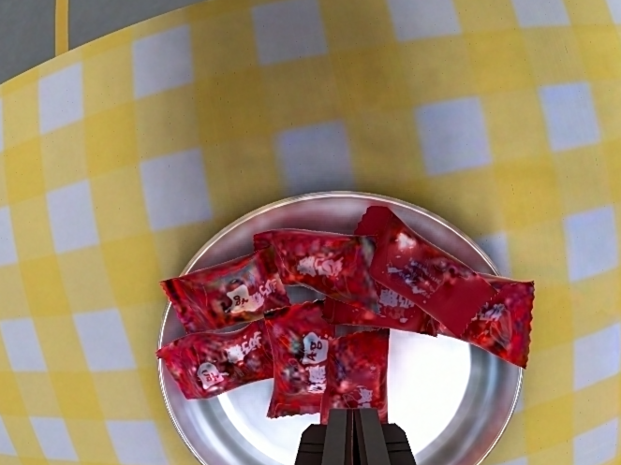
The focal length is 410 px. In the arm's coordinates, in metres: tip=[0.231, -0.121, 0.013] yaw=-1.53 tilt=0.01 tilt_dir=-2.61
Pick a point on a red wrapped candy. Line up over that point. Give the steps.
Red wrapped candy: at (197, 295)
Where the gripper would land: (350, 394)
Gap right in the image ~ -0.052 m
Gap up in the image ~ 0.038 m
Image right, in the arm's axes = (cos(yaw), sin(yaw)) = (cos(-1.53), sin(-1.53)) = (0.041, -0.999)
Image up, in the arm's axes = (-sin(yaw), cos(yaw)) = (0.999, 0.041)
Move = gap right * image right + gap up * image up = -0.052 * (0.041, -0.999) + 0.038 * (0.999, 0.041) = (0.036, 0.054) m
Target = tip + move = (0.231, -0.121) + (0.036, 0.054) = (0.267, -0.067) m
Length of the move = sqrt(0.036**2 + 0.054**2) = 0.065 m
Lined up before the move (within 0.02 m)? 0.065 >= 0.02, so no
